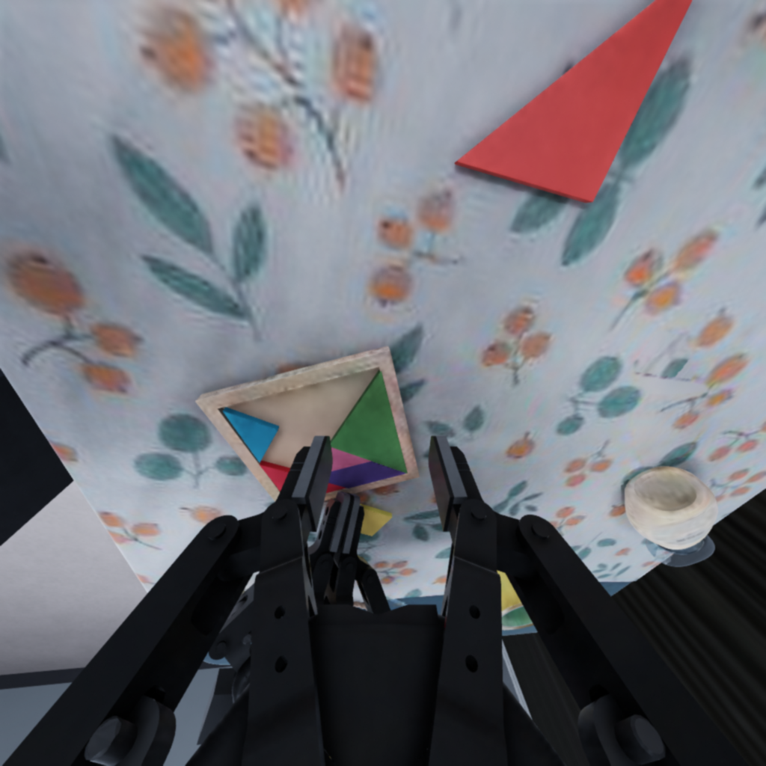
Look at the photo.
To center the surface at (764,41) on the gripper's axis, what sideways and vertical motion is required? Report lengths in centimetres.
15.8 cm to the right and 16.6 cm up
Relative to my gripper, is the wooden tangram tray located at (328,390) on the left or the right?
Left
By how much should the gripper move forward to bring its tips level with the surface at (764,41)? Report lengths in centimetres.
Around 6.2 cm
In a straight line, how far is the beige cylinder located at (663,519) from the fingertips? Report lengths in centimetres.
Around 29.0 cm
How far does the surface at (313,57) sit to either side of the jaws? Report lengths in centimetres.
2.4 cm to the left
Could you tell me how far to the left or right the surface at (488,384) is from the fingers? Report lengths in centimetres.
7.5 cm to the right
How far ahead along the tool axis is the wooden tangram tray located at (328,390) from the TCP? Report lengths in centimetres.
Around 4.3 cm
